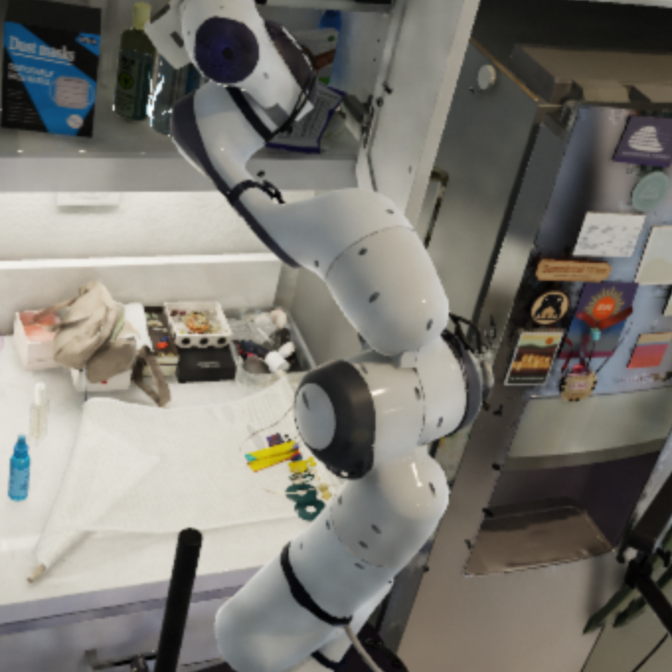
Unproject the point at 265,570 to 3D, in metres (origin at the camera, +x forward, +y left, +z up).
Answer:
(1.318, 0.082, -0.273)

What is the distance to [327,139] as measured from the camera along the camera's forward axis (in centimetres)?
183.6

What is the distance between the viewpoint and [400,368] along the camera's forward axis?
1156 millimetres

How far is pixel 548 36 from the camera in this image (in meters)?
1.651

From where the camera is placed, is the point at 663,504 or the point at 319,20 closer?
the point at 663,504

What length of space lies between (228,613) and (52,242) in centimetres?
97.6

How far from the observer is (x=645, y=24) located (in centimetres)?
179.2

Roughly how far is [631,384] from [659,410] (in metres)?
0.105

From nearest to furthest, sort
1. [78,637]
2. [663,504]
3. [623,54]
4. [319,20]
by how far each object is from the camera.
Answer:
1. [663,504]
2. [623,54]
3. [78,637]
4. [319,20]

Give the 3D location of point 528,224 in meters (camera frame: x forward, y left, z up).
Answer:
(1.460, -0.251, 0.146)

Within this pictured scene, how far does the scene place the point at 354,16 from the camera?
1.838m

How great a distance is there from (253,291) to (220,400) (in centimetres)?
27.4

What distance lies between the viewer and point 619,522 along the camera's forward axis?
1.937m

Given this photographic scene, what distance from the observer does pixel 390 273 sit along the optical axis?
1127 millimetres

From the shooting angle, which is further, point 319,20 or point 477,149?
point 319,20

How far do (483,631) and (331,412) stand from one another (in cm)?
97.5

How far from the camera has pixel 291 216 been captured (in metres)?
1.198
